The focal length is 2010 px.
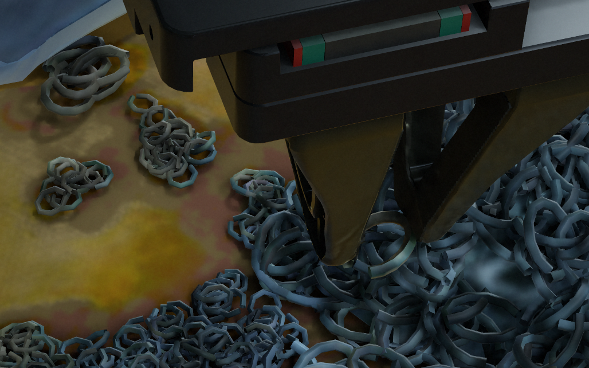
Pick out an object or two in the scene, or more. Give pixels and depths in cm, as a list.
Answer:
- loose metal link [405,247]: 39.9 cm

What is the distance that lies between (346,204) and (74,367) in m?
0.136

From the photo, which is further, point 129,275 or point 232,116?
point 129,275

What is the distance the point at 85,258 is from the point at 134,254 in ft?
0.041

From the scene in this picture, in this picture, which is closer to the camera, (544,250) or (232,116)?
(232,116)

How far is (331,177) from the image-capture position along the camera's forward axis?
34.5 cm

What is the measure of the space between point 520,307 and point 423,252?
2.6cm

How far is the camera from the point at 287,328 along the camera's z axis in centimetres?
48.4

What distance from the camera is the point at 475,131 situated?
0.356 meters

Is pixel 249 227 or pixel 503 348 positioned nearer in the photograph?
pixel 503 348

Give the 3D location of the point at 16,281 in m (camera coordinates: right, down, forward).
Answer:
(-0.070, 0.024, 0.503)

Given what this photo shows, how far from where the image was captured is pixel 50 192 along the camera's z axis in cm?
52.0

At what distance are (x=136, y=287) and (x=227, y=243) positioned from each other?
2.6 centimetres

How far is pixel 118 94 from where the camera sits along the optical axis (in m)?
0.550

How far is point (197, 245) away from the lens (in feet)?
1.670

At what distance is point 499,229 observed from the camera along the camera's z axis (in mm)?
478

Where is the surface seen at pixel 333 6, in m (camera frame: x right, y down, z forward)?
(0.006, -0.027, 0.304)

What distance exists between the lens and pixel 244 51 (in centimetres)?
30.7
